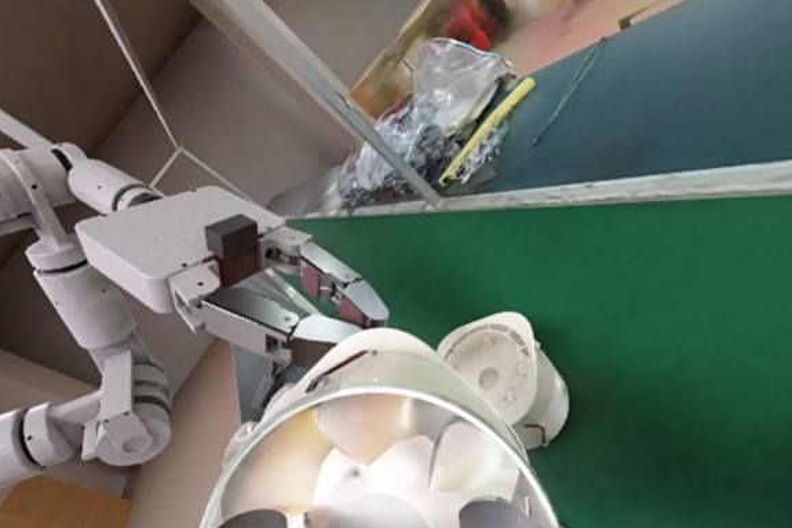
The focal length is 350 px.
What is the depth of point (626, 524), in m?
0.314
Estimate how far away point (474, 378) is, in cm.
43.3
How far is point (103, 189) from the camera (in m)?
0.382
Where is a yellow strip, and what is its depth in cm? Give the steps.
Pixel: (513, 95)
Edge pixels: (439, 183), (530, 78)
Apparent size = sqrt((530 - 439)^2 + (183 - 78)^2) = 139 px
Physical size: about 34.4 cm
Depth = focal length * physical size / apparent size = 350 * 34.4 / 139 = 86.6 cm
